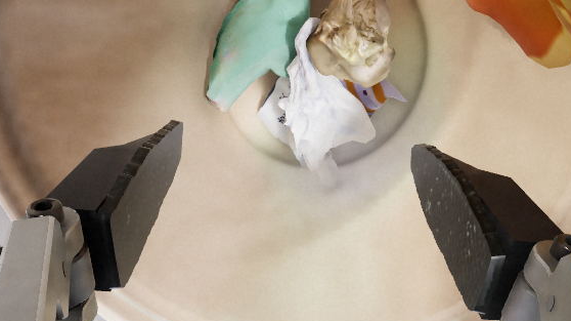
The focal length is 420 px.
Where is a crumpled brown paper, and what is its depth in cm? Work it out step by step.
Position in the image: (344, 48)
Endpoints: (305, 43), (387, 43)
Apparent size = 387 − 305 = 82 px
Real size ≈ 5.7 cm
Distance from the camera = focal length × real size ÷ apparent size = 420 × 5.7 ÷ 82 = 29.2 cm
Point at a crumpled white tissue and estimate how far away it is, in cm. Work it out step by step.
Position in the image: (326, 106)
Endpoints: (284, 122), (347, 90)
Apparent size = √((347 − 284)² + (122 − 90)²) = 71 px
Real size ≈ 5.8 cm
Distance from the camera = focal length × real size ÷ apparent size = 420 × 5.8 ÷ 71 = 34.3 cm
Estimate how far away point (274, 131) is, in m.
0.42
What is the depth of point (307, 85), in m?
0.33
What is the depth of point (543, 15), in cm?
15.6
